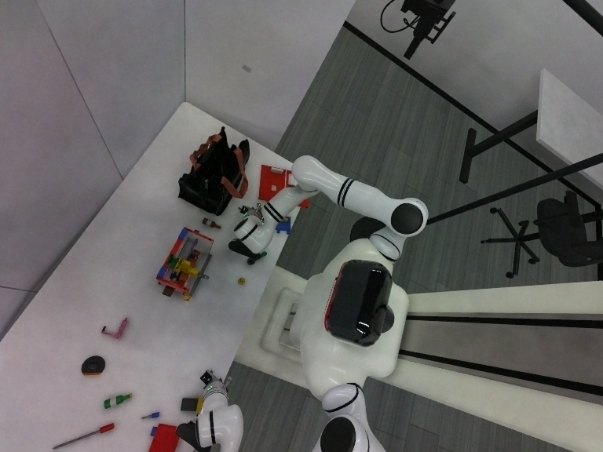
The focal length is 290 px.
Between the spot at (339, 260) and the soda machine cabinet at (189, 287), the one lying at greater depth is the soda machine cabinet at (189, 287).
Depth-wise, the black bag at (221, 183) exceeds the spot at (367, 369) by 0.308 meters.
In the depth comparison of the spot at (257, 318) and the spot at (433, 395), the closer one is the spot at (433, 395).
The estimated depth of the spot at (358, 235) from the camera is 2.109 meters.
Measured from the camera, the spot at (187, 134) is 1.101 meters away.
The depth at the spot at (260, 275) is 1.059 meters.
